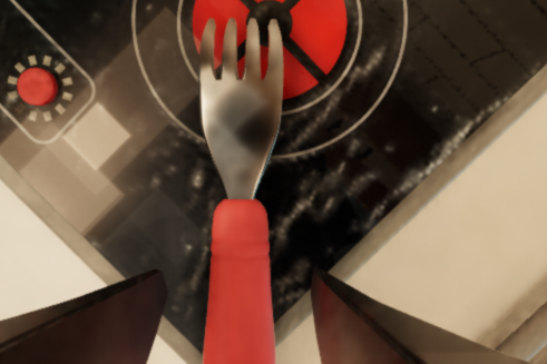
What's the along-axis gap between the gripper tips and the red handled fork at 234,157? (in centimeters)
1.9 cm.
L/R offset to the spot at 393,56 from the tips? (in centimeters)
5.1 cm right.
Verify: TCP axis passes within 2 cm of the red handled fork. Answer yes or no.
No.
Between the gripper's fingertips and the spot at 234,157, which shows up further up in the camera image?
The spot at 234,157.
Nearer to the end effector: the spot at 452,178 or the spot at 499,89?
The spot at 452,178.
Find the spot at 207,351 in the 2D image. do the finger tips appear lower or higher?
Higher.
